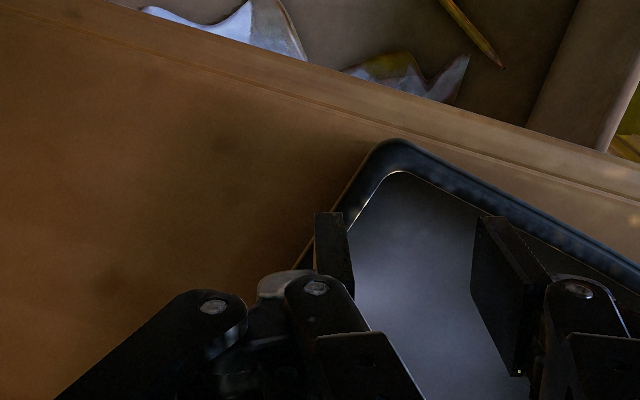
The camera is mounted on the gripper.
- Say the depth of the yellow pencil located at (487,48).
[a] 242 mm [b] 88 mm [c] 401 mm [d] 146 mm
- [c] 401 mm
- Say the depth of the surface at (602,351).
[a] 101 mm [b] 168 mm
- [a] 101 mm
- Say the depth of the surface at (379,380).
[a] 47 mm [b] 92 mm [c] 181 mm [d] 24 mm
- [b] 92 mm
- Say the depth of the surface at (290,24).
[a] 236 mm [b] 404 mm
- [b] 404 mm
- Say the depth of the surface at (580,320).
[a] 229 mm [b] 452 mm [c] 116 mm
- [c] 116 mm
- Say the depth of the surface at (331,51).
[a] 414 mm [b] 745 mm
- [a] 414 mm
